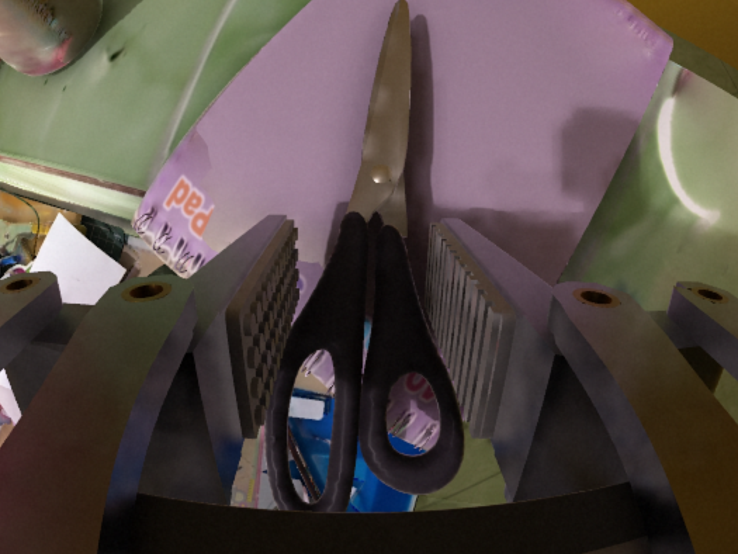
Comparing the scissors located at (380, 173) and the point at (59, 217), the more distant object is the point at (59, 217).
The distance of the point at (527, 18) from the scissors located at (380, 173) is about 105 mm.
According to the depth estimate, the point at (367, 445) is 99 mm from the camera.
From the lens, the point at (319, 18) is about 144 mm away.
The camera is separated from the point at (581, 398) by 44 mm.
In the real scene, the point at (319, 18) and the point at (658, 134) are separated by 149 mm, point to point.
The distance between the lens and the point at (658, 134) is 152 mm.
